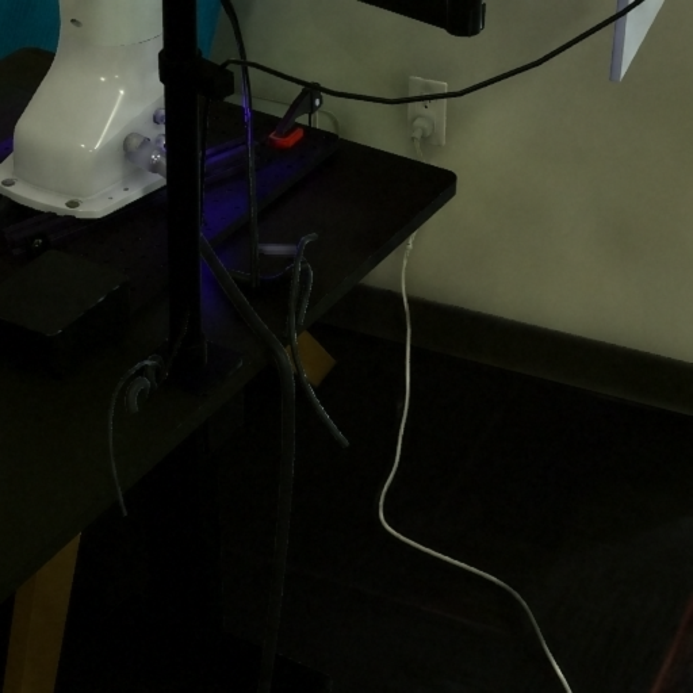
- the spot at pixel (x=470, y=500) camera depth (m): 2.78
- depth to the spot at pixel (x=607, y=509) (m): 2.76
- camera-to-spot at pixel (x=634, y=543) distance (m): 2.70
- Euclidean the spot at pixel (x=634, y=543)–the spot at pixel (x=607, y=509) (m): 0.08
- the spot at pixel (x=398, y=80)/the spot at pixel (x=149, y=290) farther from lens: spot at pixel (x=398, y=80)
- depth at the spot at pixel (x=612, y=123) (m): 2.74
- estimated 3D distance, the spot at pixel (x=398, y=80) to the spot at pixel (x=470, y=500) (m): 0.67
